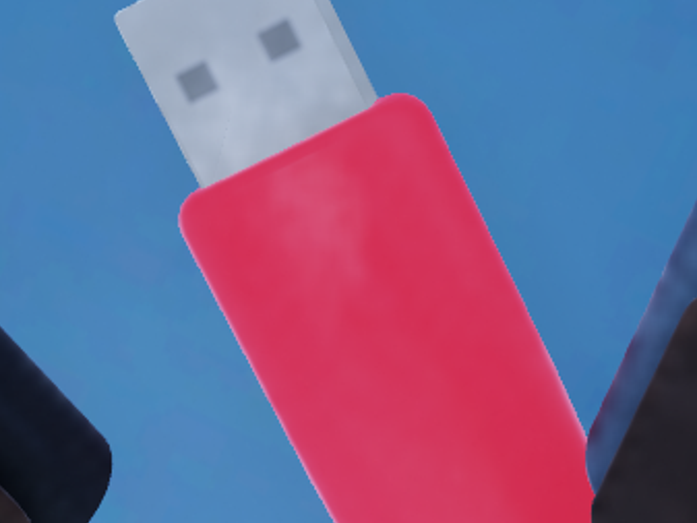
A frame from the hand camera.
Quick one: depth of the red usb flash drive at [505, 495]?
(a) 0.059 m (b) 0.037 m (c) 0.092 m (d) 0.145 m
c
is the surface at [48, 195] closer than 0.2 m to the camera
(a) No (b) Yes
b
Tell me if the surface at [174, 495] is nearer to the camera than 0.05 m.
(a) No (b) Yes
a
What distance separates the surface at [278, 435] from the camera?
(a) 0.104 m (b) 0.197 m (c) 0.055 m (d) 0.029 m
a
distance from camera to the surface at [294, 232]?
(a) 0.090 m (b) 0.045 m
a
what is distance of the surface at [238, 453] to the camera
(a) 0.105 m (b) 0.204 m (c) 0.400 m (d) 0.053 m
a
